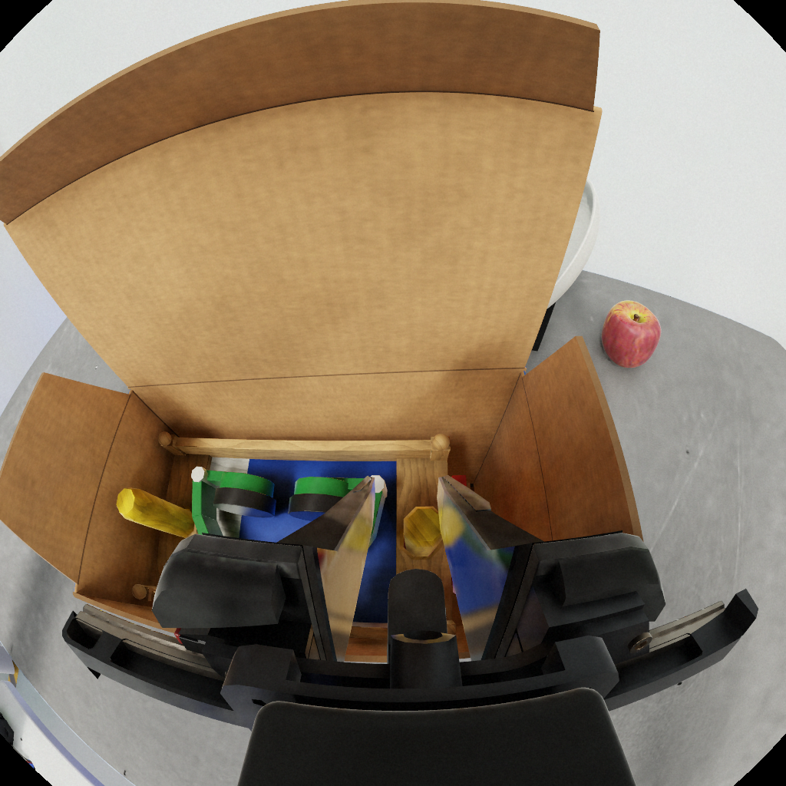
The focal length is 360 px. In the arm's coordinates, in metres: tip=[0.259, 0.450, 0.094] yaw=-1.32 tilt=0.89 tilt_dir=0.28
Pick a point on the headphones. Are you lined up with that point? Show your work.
Headphones: pixel (248, 500)
Where the gripper would land if lowered vertically: (407, 522)
Gap right in the picture ~ -0.079 m
Gap up in the picture ~ 0.002 m
Picture right, in the arm's axes = (cos(yaw), sin(yaw)) = (cos(-1.32), sin(-1.32)) = (0.248, -0.969)
Picture up, in the arm's axes = (-sin(yaw), cos(yaw)) = (0.969, 0.248)
Move = gap right * picture right + gap up * picture up = -0.079 * (0.248, -0.969) + 0.002 * (0.969, 0.248) = (-0.018, 0.077) m
Target = tip + move = (0.259, 0.450) + (-0.018, 0.077) = (0.241, 0.527) m
Length of the move = sqrt((-0.018)**2 + 0.077**2) = 0.079 m
Lined up (within 0.02 m)? 0.079 >= 0.02, so no
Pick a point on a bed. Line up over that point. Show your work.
Bed: pixel (170, 515)
Where the gripper would land if lowered vertically: (407, 522)
Gap right in the picture ~ -0.130 m
Gap up in the picture ~ -0.011 m
Picture right, in the arm's axes = (cos(yaw), sin(yaw)) = (cos(-1.32), sin(-1.32)) = (0.248, -0.969)
Picture up, in the arm's axes = (-sin(yaw), cos(yaw)) = (0.969, 0.248)
Move = gap right * picture right + gap up * picture up = -0.130 * (0.248, -0.969) + (-0.011) * (0.969, 0.248) = (-0.043, 0.123) m
Target = tip + move = (0.259, 0.450) + (-0.043, 0.123) = (0.216, 0.573) m
Length of the move = sqrt((-0.043)**2 + 0.123**2) = 0.130 m
Already lined up (within 0.02 m)? 0.130 >= 0.02, so no
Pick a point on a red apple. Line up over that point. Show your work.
Red apple: pixel (630, 335)
Where the gripper would land if lowered vertically: (407, 522)
Gap right in the picture ~ 0.237 m
Gap up in the picture ~ 0.182 m
Picture right, in the arm's axes = (cos(yaw), sin(yaw)) = (cos(-1.32), sin(-1.32)) = (0.248, -0.969)
Picture up, in the arm's axes = (-sin(yaw), cos(yaw)) = (0.969, 0.248)
Move = gap right * picture right + gap up * picture up = 0.237 * (0.248, -0.969) + 0.182 * (0.969, 0.248) = (0.235, -0.185) m
Target = tip + move = (0.259, 0.450) + (0.235, -0.185) = (0.494, 0.265) m
Length of the move = sqrt(0.235**2 + (-0.185)**2) = 0.299 m
Already lined up (within 0.02 m)? 0.299 >= 0.02, so no
